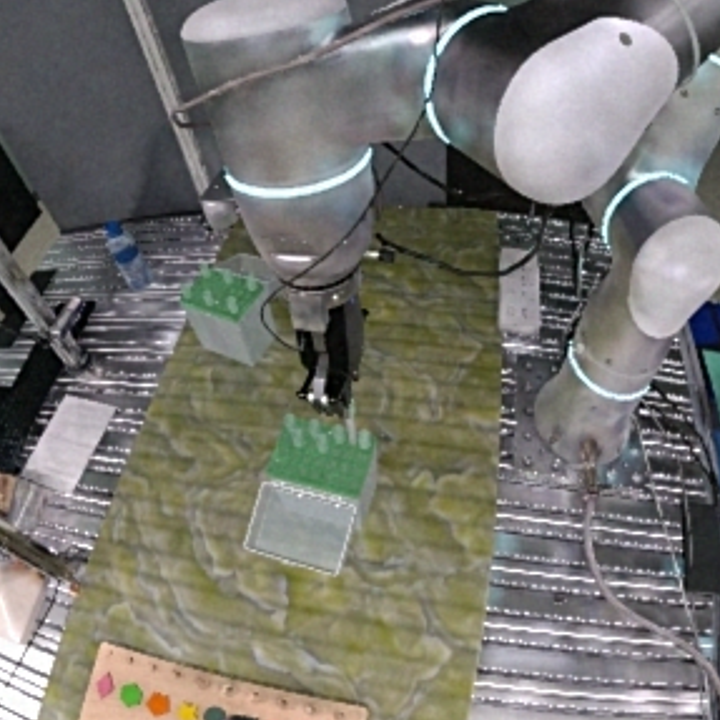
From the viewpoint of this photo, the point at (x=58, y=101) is 95.2 cm away.
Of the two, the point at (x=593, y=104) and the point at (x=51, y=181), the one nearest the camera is the point at (x=593, y=104).
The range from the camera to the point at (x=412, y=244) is 109.2 cm.
